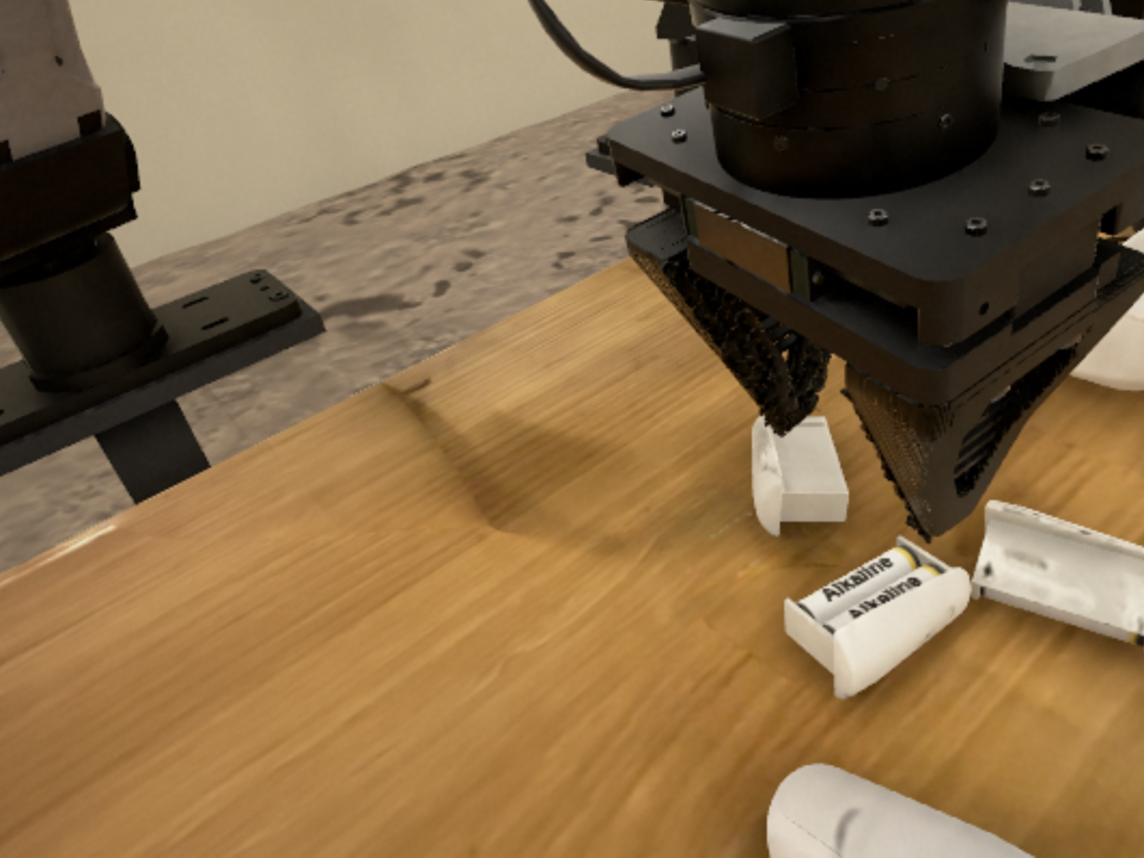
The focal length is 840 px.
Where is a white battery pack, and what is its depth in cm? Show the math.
Position in the image: (893, 626)
Endpoints: (853, 571), (914, 651)
Size in the image = sqrt((914 - 853)^2 + (651 - 571)^2) = 101 px
Actual size: about 2.9 cm
Distance = focal length * actual size / size in the image = 840 * 2.9 / 101 = 24.1 cm
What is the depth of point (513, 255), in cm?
102.0
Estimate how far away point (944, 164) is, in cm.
15.3
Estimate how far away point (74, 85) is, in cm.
35.0
